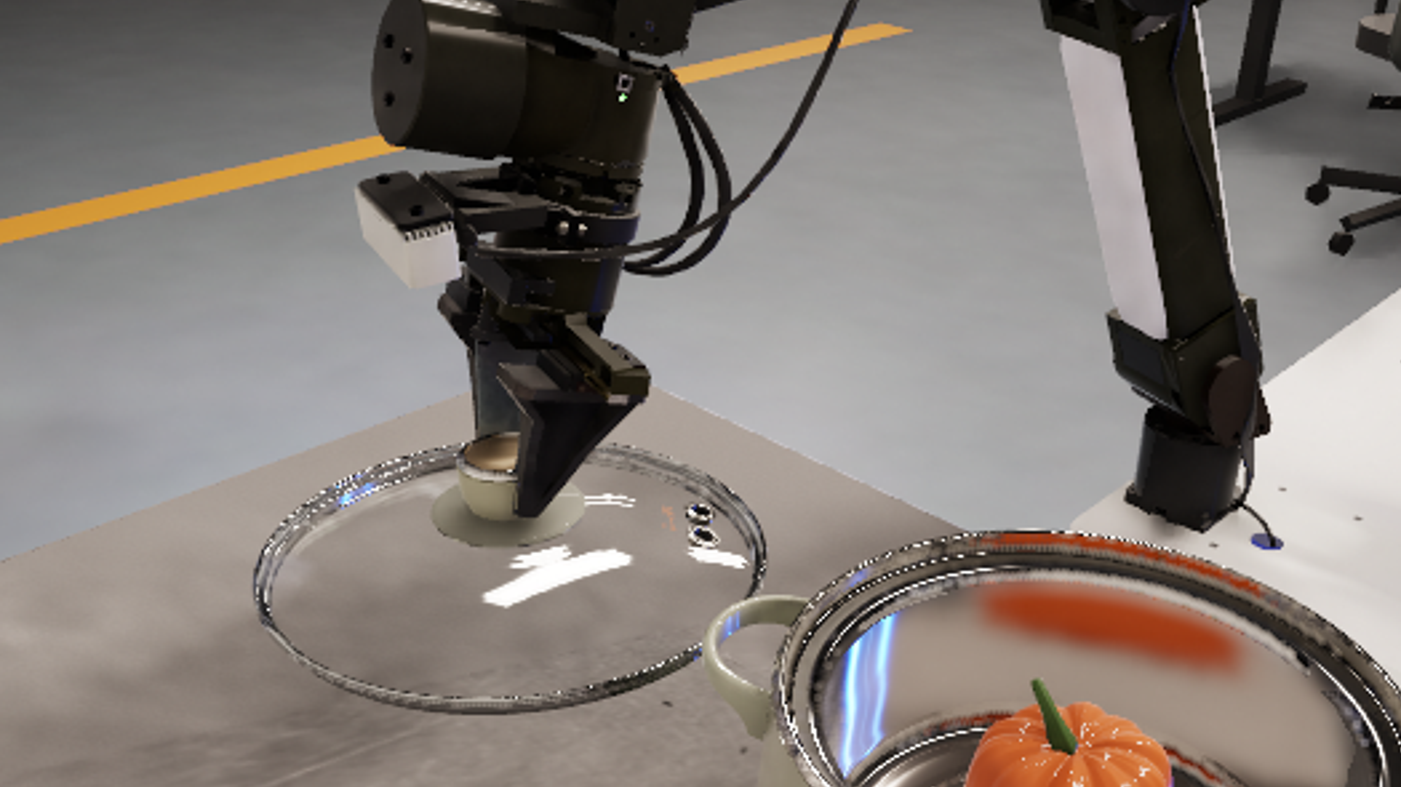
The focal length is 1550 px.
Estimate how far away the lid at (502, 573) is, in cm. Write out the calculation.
Real size ≈ 23.3 cm
Edges: (254, 573), (765, 573)
Size in the image = 765 - 254 = 511 px
Depth = focal length * real size / size in the image = 1550 * 23.3 / 511 = 70.7 cm
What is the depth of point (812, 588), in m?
0.88
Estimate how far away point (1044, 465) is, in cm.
261.7
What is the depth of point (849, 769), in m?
0.65
